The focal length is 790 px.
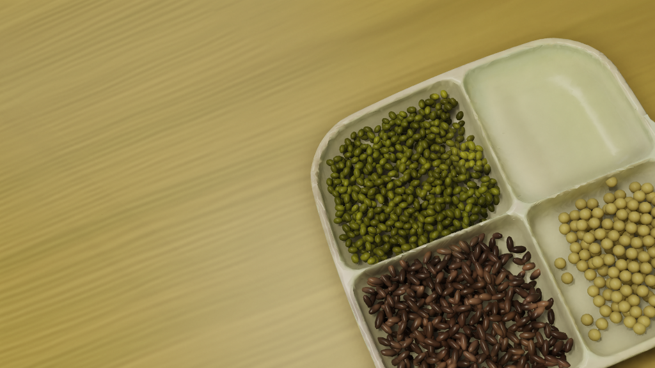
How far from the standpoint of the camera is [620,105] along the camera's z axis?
0.39 metres

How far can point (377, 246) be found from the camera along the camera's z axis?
39.9 cm

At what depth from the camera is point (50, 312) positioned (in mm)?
433

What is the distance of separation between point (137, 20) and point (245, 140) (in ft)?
0.37

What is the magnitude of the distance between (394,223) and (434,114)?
0.200 ft

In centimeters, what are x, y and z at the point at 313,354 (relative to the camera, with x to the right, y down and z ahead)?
(-0.7, 8.6, 39.4)

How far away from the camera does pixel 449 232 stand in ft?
1.26

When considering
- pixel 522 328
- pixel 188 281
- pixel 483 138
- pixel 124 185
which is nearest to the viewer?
pixel 522 328

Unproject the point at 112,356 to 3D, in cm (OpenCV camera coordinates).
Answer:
(-11.3, 9.1, 41.6)

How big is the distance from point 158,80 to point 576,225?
9.84 inches

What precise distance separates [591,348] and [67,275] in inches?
10.91

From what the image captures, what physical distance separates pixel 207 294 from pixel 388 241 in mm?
102

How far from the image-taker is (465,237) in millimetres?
385

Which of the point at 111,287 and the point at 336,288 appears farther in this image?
the point at 111,287

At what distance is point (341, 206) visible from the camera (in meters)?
0.40

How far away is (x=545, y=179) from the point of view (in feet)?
1.30

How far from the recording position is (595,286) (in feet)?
1.21

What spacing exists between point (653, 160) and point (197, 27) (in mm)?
266

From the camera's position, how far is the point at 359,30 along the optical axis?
449 mm

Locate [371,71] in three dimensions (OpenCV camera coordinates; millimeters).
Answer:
(24, -63, 439)

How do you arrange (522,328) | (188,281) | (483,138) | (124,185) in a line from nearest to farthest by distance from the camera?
(522,328), (483,138), (188,281), (124,185)

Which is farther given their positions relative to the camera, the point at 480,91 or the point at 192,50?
the point at 192,50
